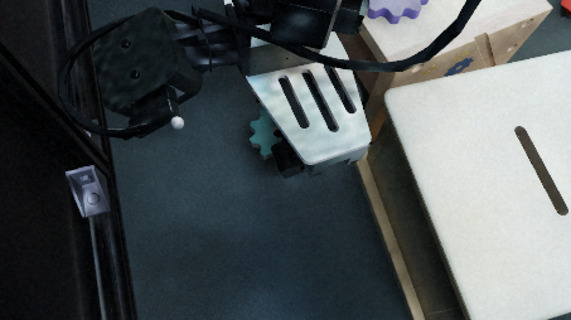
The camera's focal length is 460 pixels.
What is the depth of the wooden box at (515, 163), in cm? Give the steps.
Physical size ≈ 15.1 cm
Endpoints: (486, 68), (562, 314)
Apparent size = √((562 - 486)² + (314 - 68)²) = 257 px
Depth = focal length · physical size / apparent size = 460 · 15.1 / 257 = 27.0 cm
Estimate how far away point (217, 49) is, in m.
0.251
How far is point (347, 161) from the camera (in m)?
0.277
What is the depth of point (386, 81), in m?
0.306
